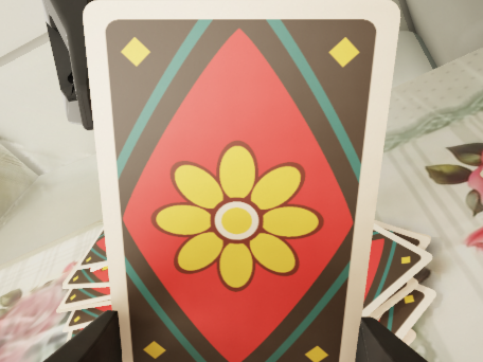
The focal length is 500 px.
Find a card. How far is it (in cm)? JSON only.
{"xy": [236, 89], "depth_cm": 8.9}
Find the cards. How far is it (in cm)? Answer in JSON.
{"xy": [73, 296], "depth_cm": 34.0}
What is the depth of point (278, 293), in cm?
10.5
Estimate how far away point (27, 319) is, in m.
0.356
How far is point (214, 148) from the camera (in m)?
0.093
